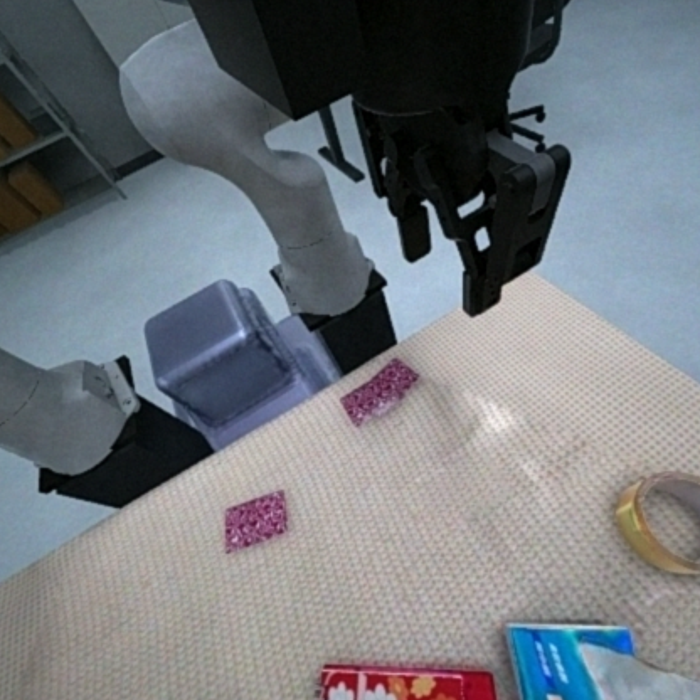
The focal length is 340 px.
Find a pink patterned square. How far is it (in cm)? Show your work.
Location: (270, 509)
Opposite edges: (225, 531), (285, 510)
Size in pixels = sqrt((285 - 225)**2 + (531 - 510)**2) = 64 px
Actual size ~ 8.5 cm
Depth = focal length * actual size / size in pixels = 340 * 8.5 / 64 = 45.2 cm
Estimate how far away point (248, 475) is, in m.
0.50
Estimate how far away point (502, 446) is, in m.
0.44
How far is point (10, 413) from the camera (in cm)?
45.5
